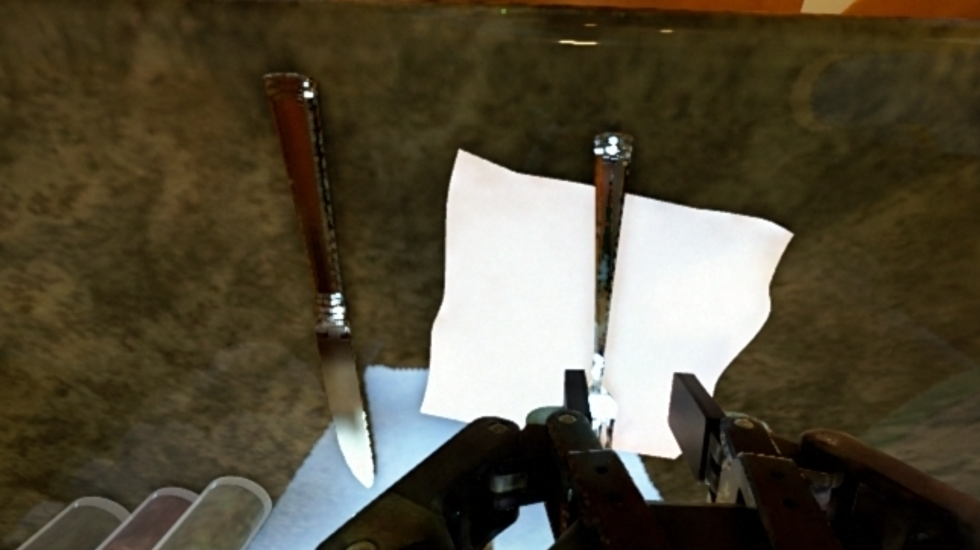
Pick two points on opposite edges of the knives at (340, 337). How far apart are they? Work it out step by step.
Real size ≈ 22.5 cm
Edge pixels: (287, 72), (370, 484)
Apparent size = √((370 − 287)² + (484 − 72)²) = 420 px
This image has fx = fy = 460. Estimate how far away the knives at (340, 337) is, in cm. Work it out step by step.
Distance = focal length × real size ÷ apparent size = 460 × 22.5 ÷ 420 = 24.6 cm
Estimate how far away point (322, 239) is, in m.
0.217
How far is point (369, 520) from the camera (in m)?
0.084
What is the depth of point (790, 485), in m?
0.090
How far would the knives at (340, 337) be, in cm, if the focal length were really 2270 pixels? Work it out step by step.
Distance = focal length × real size ÷ apparent size = 2270 × 22.5 ÷ 420 = 121.6 cm
